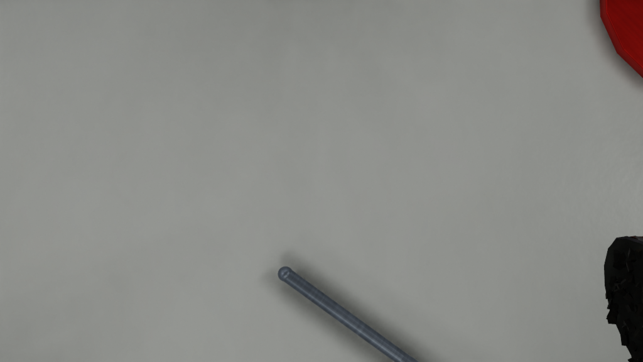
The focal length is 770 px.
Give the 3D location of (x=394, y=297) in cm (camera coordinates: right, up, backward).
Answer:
(2.1, -3.4, -22.4)

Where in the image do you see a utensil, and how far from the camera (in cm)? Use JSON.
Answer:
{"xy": [360, 325], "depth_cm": 21.6}

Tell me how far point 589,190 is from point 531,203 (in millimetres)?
18

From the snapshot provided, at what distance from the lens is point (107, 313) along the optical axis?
0.220 m

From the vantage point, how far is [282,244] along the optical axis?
22.4cm

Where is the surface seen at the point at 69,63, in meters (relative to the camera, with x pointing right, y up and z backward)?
(-0.074, 0.034, -0.225)

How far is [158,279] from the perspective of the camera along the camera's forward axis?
8.72 inches

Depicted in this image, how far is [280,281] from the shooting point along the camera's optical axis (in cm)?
22.3

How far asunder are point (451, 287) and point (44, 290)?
4.62 inches

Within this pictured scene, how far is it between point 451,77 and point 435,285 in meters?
0.062

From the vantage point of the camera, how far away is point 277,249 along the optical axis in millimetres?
224

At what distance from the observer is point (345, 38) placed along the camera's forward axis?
0.230 m

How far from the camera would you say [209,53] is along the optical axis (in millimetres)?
228

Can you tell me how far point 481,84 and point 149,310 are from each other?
0.118 m

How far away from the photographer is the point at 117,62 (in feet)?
0.742
